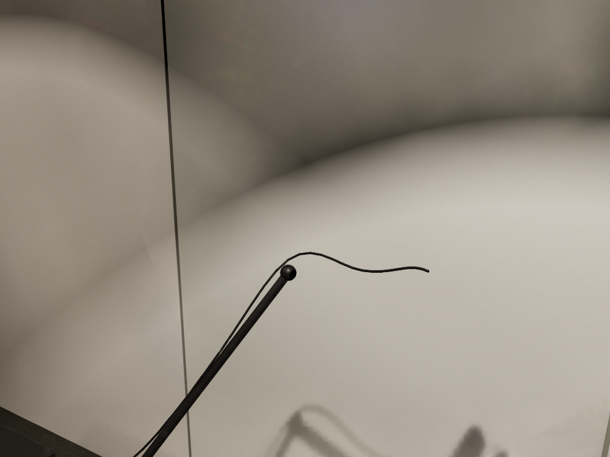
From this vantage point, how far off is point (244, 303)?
1.92 m.
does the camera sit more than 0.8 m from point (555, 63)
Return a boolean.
True
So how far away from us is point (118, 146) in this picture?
2.00 m.
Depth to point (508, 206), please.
1.44 m.
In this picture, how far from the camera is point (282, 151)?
1.70 m.
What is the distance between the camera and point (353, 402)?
1.82 m.
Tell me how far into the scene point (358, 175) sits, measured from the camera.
1.61 m.
